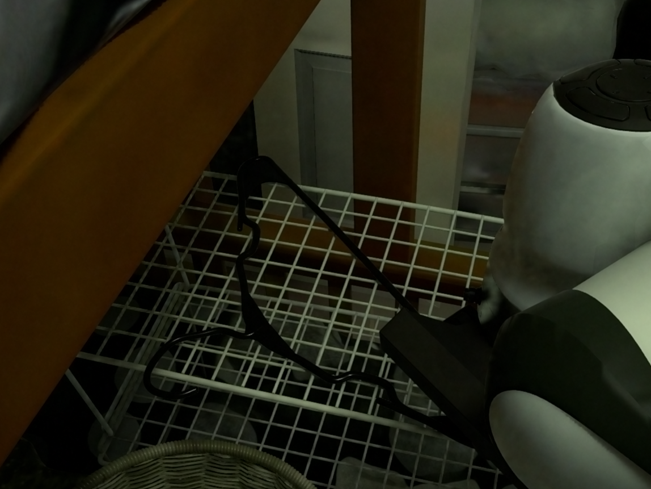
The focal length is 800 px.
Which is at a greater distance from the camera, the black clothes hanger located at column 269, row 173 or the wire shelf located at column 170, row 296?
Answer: The wire shelf is the more distant one.
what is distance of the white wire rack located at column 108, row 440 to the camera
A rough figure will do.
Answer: That's 0.87 metres.
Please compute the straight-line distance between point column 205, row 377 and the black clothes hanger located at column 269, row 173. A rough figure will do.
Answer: It's about 0.40 metres.
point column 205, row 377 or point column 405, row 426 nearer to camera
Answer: Point column 405, row 426, by the look of it.
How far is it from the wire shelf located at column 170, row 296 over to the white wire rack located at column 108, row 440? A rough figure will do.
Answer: I get 0.19 metres.
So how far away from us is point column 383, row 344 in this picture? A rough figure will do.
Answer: 0.50 metres, roughly.
